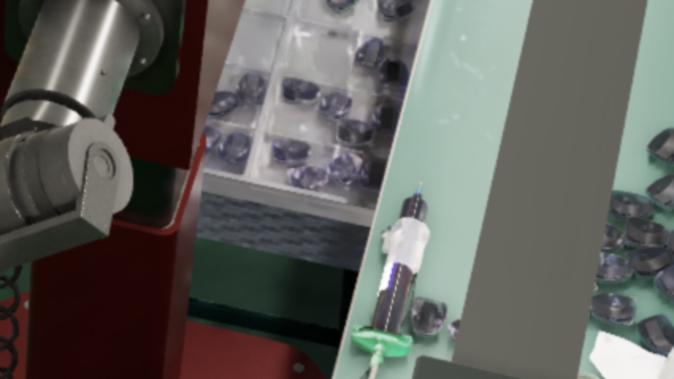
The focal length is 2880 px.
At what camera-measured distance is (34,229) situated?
2134 mm

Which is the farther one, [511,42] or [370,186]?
[370,186]

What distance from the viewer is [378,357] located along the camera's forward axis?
267.0 cm

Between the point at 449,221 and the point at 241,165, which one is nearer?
the point at 449,221

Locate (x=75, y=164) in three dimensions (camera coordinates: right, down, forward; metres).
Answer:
(-0.192, -0.019, 2.124)

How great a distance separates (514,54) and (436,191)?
21.2 cm

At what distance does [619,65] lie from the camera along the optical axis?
175.2cm

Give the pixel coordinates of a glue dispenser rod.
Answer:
[390,290]

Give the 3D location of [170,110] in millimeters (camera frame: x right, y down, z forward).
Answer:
(-140, -67, 2431)

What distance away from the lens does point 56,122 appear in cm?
218.9

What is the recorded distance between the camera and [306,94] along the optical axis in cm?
329.7

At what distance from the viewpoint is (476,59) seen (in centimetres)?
296.1

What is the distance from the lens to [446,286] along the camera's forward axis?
2.760 m

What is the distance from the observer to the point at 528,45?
1.755m

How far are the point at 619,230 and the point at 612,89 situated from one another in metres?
1.082

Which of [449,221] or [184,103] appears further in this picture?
[449,221]

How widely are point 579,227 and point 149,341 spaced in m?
1.162

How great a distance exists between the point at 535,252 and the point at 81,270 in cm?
112.4

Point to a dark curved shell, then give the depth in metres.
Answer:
[636,233], 2.819 metres
